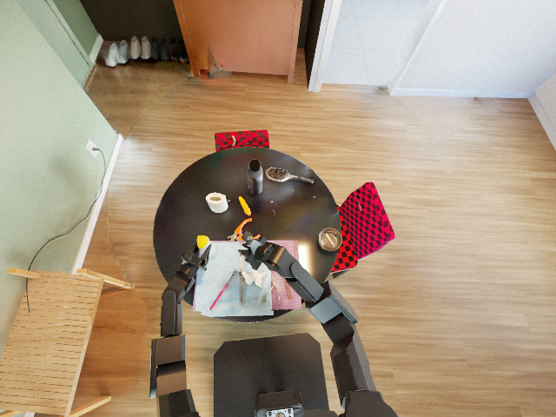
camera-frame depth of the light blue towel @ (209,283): 1.1 m
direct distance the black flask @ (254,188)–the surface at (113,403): 1.5 m
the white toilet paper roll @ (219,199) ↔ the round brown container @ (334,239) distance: 0.6 m
